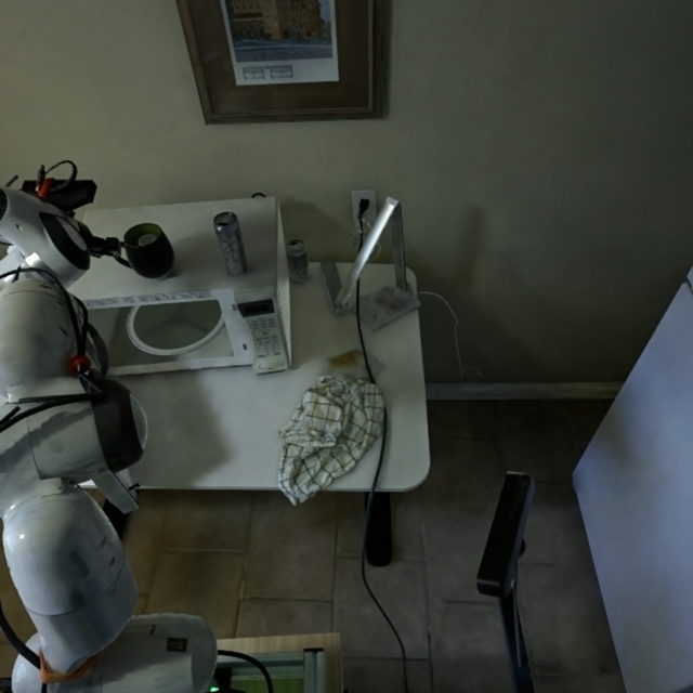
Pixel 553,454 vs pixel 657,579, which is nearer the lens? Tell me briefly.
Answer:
Pixel 657,579, by the look of it.
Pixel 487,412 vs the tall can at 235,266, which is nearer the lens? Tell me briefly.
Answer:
The tall can at 235,266, by the look of it.
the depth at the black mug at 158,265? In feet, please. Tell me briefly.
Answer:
4.2 feet from the camera.
